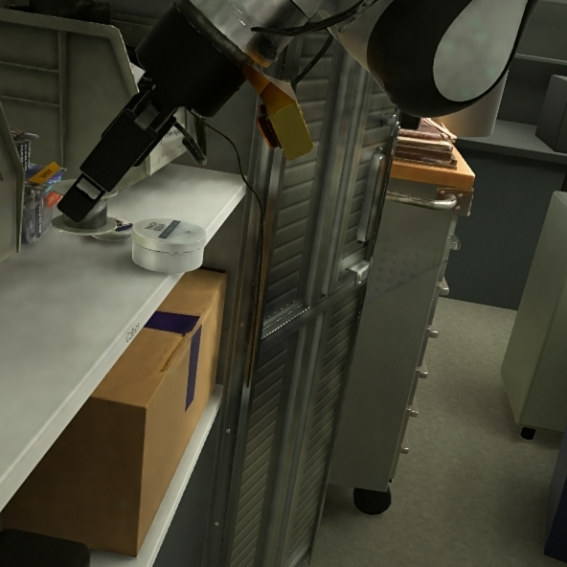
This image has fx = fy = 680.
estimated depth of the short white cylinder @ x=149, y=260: 0.567 m
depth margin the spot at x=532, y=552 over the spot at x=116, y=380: 1.063 m
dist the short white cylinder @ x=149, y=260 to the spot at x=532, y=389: 1.785 m
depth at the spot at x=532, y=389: 2.085 m
